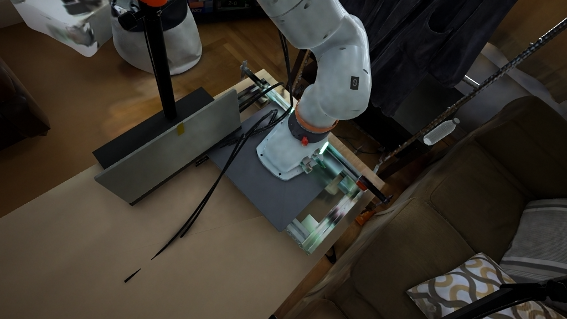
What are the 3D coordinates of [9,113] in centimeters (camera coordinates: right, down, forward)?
(-116.5, -19.7, 117.3)

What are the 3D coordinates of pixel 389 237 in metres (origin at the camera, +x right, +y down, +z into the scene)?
(0.448, 0.329, 1.164)

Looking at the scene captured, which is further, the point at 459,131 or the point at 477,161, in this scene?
the point at 459,131

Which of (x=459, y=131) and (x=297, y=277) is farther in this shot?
(x=459, y=131)

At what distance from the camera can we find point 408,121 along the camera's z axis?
4.870 ft

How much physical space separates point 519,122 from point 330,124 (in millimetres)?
1250

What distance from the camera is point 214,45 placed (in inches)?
78.34

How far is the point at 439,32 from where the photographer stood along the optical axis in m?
0.917

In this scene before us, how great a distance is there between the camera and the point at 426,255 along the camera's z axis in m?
1.132

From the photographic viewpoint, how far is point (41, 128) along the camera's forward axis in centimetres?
132.7

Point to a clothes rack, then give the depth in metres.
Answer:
(439,118), 1.254 metres

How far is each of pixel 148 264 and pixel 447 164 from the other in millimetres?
1419

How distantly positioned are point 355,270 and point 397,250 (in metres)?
0.200

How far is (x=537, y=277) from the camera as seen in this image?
1.092 m

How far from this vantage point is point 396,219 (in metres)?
1.219

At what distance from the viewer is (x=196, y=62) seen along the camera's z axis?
1.864 m

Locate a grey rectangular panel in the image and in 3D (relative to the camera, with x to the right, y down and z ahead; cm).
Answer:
(179,142), at (-25.0, -4.2, 66.0)

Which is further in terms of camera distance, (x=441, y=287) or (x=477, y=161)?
(x=477, y=161)

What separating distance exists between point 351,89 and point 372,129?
1.292 meters
